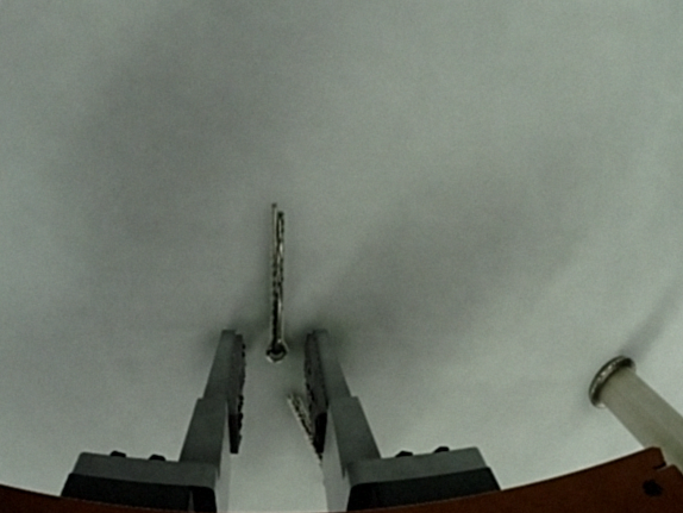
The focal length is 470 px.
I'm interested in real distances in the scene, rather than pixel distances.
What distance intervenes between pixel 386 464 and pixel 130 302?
0.099 metres

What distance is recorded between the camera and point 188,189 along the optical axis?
13.2 centimetres

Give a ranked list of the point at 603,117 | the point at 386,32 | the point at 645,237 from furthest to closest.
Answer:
the point at 645,237 → the point at 603,117 → the point at 386,32

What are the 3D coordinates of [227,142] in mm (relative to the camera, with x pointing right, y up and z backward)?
(-32, 33, -129)

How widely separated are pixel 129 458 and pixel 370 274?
94mm

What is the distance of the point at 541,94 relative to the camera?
13.9 centimetres

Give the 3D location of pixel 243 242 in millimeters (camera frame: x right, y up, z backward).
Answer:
(-30, 4, -140)

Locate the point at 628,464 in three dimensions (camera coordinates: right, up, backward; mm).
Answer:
(58, -42, -77)

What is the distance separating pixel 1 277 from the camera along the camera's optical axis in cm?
13.2

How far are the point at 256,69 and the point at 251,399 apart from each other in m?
0.111

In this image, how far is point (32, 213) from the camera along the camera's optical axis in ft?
0.414

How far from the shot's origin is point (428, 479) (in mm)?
81

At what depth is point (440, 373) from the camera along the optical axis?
169mm

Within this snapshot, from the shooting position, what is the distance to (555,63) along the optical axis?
13.7 cm

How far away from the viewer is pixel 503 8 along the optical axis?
0.128 metres

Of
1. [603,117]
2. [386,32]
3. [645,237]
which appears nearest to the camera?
[386,32]

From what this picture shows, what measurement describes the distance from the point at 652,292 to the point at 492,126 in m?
0.113

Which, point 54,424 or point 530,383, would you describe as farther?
point 530,383

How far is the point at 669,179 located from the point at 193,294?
7.37 inches

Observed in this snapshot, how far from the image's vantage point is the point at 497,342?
16.9 centimetres

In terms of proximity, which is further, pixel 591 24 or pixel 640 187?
pixel 640 187

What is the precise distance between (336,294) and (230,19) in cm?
9.0
